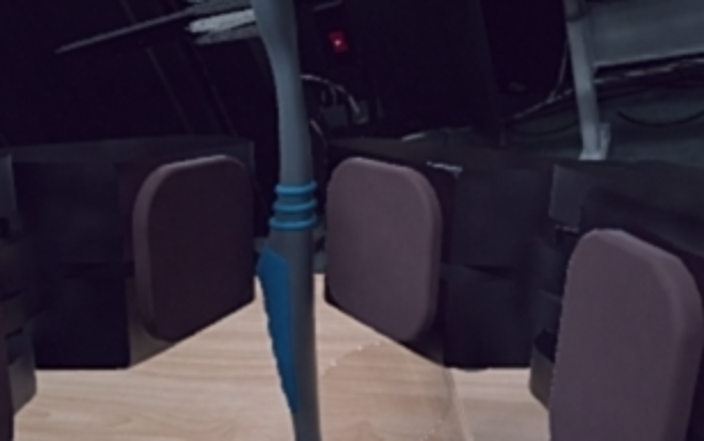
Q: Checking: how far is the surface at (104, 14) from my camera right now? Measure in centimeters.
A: 169.2
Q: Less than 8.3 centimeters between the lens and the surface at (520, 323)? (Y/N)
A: N
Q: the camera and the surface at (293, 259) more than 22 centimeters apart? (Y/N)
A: N
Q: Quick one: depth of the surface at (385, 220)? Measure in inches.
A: 4.4
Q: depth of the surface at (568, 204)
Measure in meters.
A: 0.092
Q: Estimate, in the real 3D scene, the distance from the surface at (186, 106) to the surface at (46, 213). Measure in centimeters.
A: 174.0
